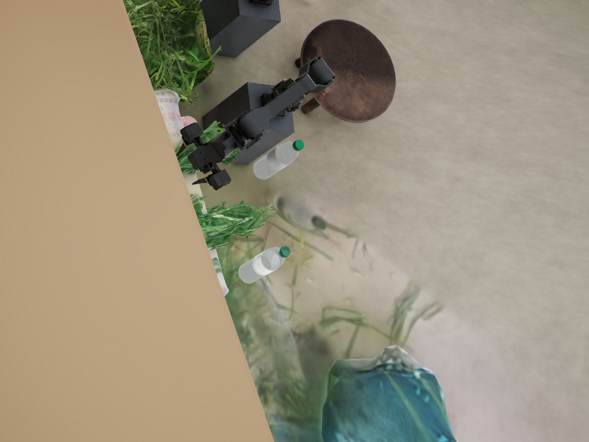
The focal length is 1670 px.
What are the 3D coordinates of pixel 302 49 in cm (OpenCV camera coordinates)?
(2.4, -52.2, 508.9)

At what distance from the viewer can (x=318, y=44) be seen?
5.080 m

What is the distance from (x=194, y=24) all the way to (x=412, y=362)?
1.197 metres

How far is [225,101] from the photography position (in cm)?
487.5

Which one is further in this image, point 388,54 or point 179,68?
point 388,54

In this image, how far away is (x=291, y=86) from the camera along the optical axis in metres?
4.347

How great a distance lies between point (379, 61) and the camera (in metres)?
5.185

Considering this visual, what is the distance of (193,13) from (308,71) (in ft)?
2.189

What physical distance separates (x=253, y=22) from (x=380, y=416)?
1207mm

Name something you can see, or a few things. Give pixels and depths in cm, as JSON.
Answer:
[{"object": "plastic bottle", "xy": [253, 266], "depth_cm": 480.5}]

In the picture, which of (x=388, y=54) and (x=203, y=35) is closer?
(x=203, y=35)

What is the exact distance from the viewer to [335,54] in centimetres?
510.0

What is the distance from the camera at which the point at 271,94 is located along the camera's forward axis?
4728 mm

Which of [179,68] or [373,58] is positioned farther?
[373,58]

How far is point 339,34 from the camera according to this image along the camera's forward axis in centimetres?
513.3

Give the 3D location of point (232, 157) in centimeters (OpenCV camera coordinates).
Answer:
(-17.4, -17.7, 465.0)

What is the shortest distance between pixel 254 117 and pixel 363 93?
0.856m

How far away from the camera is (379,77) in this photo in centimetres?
516.3
